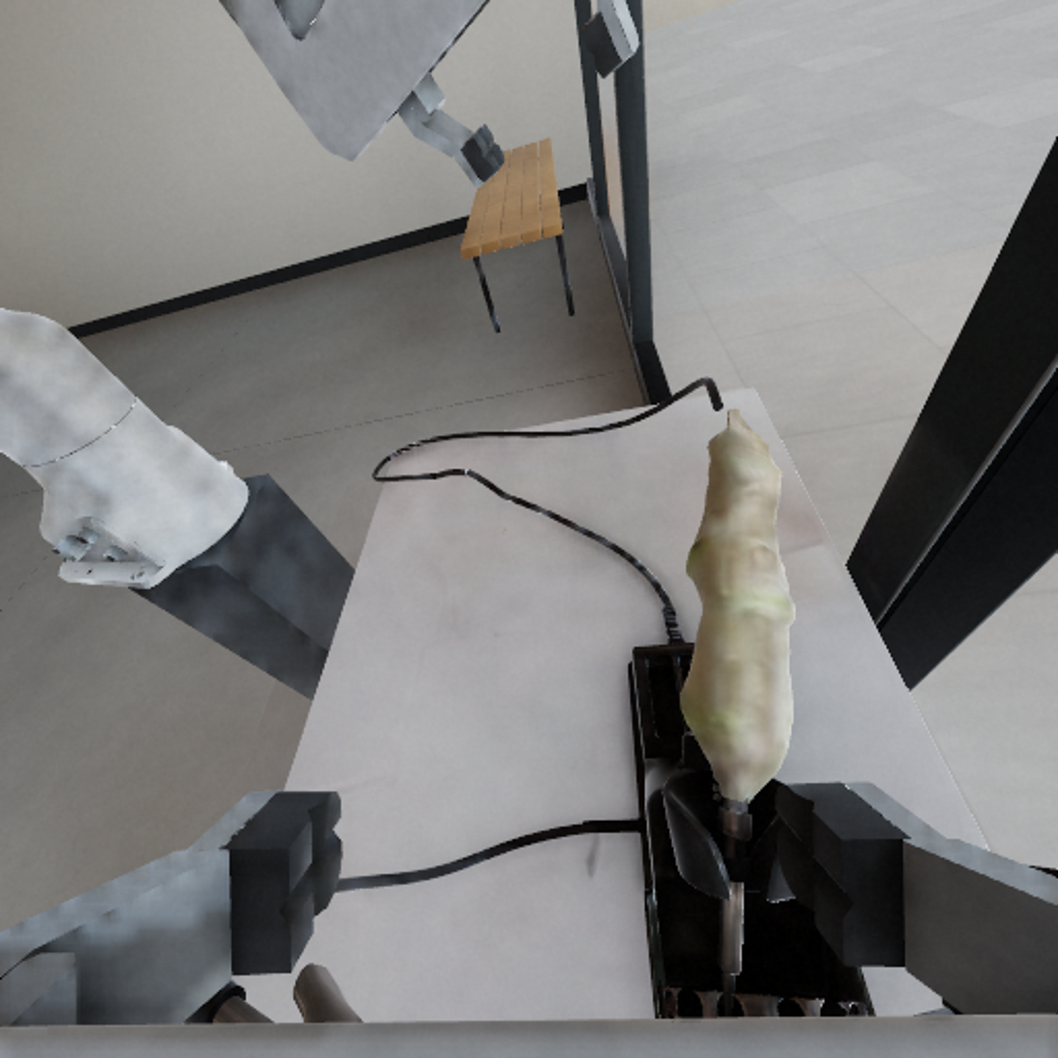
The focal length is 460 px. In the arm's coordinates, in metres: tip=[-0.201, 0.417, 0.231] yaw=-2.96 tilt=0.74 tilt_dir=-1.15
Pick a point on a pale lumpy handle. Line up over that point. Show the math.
Pale lumpy handle: at (744, 616)
Going straight down, the gripper lands at: (632, 886)
Error right in the picture ≈ 0.065 m
Error up in the picture ≈ 0.079 m
Picture right, in the arm's axes = (cos(yaw), sin(yaw)) = (cos(-2.96), sin(-2.96)) = (-0.984, -0.181)
Picture up, in the arm's axes = (-sin(yaw), cos(yaw)) = (0.181, -0.984)
Move = error right · picture right + error up · picture up = 0.065 · (-0.984, -0.181) + 0.079 · (0.181, -0.984) = (-0.050, -0.090) m
New position = tip + move = (-0.201, 0.417) + (-0.050, -0.090) = (-0.251, 0.327) m
Length of the move = √((-0.050)² + (-0.090)²) = 0.103 m
Lined up before moving (within 0.02 m)? 0.103 ≥ 0.02, so no
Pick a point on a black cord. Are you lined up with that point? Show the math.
Black cord: at (718, 403)
Going straight down, the gripper lands at: (632, 886)
Error right in the picture ≈ 0.085 m
Error up in the picture ≈ 0.196 m
Picture right, in the arm's axes = (cos(yaw), sin(yaw)) = (cos(-2.96), sin(-2.96)) = (-0.984, -0.181)
Picture up, in the arm's axes = (-sin(yaw), cos(yaw)) = (0.181, -0.984)
Move = error right · picture right + error up · picture up = 0.085 · (-0.984, -0.181) + 0.196 · (0.181, -0.984) = (-0.048, -0.208) m
New position = tip + move = (-0.201, 0.417) + (-0.048, -0.208) = (-0.249, 0.209) m
Length of the move = √((-0.048)² + (-0.208)²) = 0.213 m
Lined up (within 0.02 m)? 0.213 ≥ 0.02, so no
